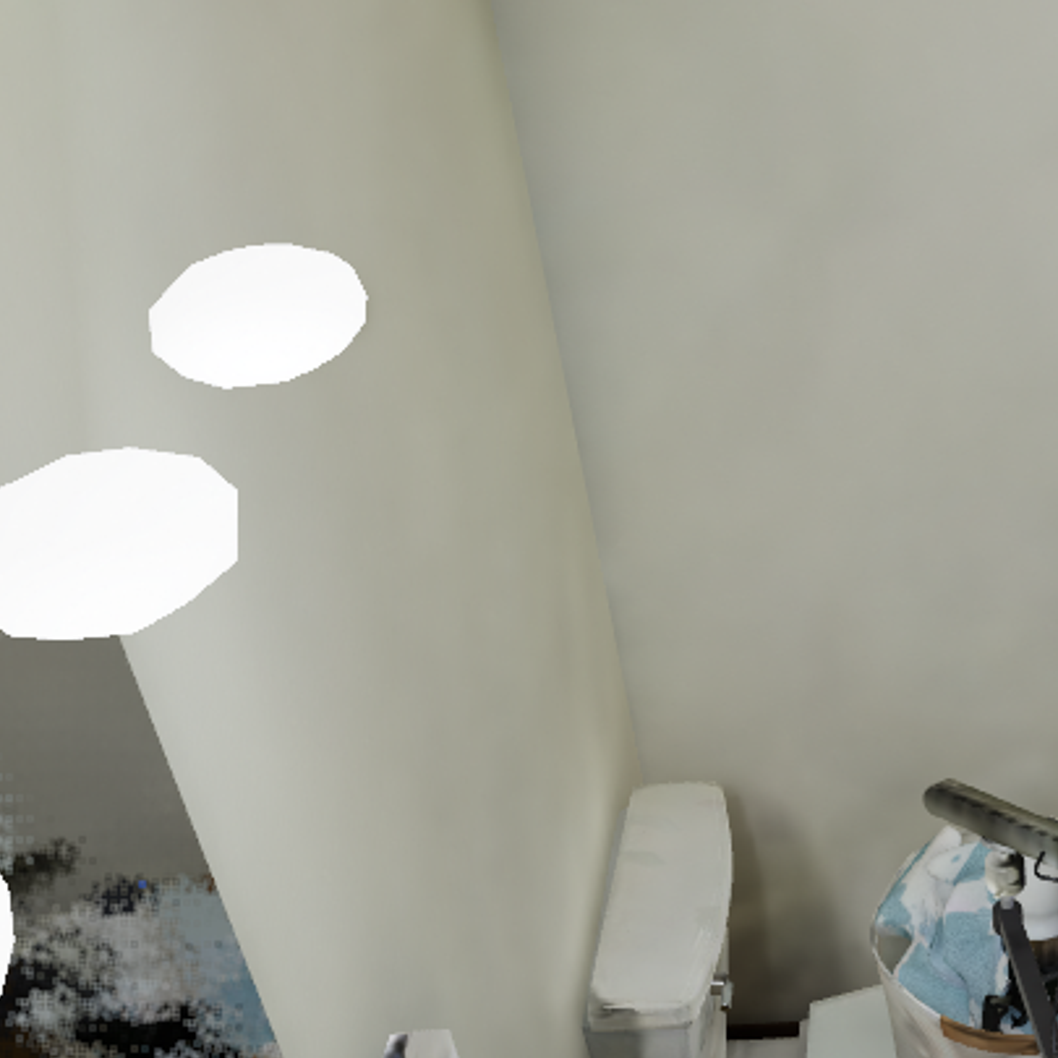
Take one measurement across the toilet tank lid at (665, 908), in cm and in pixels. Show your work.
Real size ≈ 17.0 cm
Opposite edges: (608, 897), (726, 921)
Size in the image = √((726 − 608)² + (921 − 897)²) = 120 px
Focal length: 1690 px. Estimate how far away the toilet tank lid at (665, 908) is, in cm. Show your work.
Distance = focal length × real size ÷ size in the image = 1690 × 17.0 ÷ 120 = 239.4 cm
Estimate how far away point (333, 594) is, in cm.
138.6
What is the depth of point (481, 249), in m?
1.978
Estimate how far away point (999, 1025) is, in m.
2.106
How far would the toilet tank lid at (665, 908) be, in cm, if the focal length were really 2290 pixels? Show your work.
Distance = focal length × real size ÷ size in the image = 2290 × 17.0 ÷ 120 = 324.4 cm
